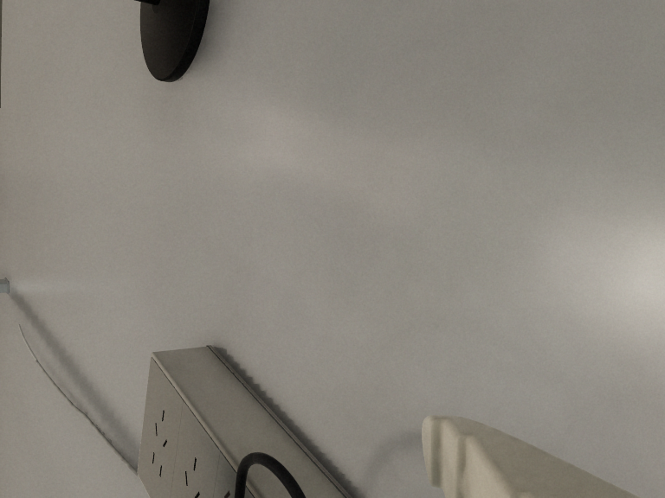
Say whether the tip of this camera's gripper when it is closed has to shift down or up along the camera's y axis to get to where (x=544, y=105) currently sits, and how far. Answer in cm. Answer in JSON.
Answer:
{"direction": "up", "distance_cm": 7.4}

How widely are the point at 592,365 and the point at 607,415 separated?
0.045 feet

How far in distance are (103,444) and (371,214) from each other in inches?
17.14

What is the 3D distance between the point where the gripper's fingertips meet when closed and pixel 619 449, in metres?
0.098

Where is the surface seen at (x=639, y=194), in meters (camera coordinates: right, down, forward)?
(0.080, -0.014, 0.158)

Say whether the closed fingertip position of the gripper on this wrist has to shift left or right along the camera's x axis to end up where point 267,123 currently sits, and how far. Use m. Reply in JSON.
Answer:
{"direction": "left", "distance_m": 0.033}

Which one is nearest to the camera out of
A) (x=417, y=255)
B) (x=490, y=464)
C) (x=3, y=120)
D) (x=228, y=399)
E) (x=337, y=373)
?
(x=490, y=464)

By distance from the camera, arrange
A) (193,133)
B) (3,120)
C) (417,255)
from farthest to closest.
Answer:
(3,120)
(193,133)
(417,255)

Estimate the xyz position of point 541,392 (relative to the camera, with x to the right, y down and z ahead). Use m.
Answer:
(0.063, 0.043, 0.182)

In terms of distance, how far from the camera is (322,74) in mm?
274

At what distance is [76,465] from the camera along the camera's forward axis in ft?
2.117

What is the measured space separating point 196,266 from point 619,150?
0.921 ft

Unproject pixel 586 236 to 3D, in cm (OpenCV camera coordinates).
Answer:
(7.1, -0.4, 17.0)

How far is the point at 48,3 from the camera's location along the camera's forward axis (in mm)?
752

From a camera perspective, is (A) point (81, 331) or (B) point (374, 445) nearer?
(B) point (374, 445)

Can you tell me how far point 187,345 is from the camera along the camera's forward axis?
0.401m

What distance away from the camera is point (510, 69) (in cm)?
19.1

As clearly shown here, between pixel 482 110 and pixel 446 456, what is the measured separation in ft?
0.445

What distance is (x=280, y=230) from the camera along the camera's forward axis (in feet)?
0.996

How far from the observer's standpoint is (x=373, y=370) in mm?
245

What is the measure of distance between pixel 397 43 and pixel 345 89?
0.115 ft

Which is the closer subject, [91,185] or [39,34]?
[91,185]

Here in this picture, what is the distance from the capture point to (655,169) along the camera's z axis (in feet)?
0.507

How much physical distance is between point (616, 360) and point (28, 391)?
0.896 metres

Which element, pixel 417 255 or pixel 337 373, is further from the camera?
pixel 337 373

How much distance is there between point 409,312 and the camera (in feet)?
0.748

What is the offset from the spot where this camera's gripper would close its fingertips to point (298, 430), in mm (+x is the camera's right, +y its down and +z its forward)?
(-16, 55, 184)
